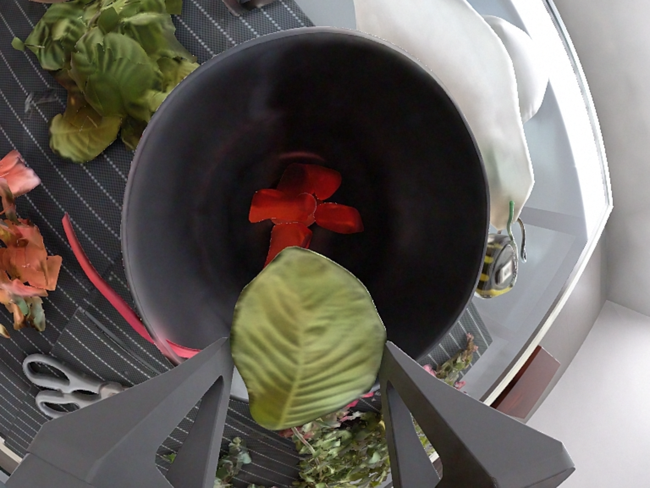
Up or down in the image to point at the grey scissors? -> down
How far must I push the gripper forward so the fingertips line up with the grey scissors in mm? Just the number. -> 48
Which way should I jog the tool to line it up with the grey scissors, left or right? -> left
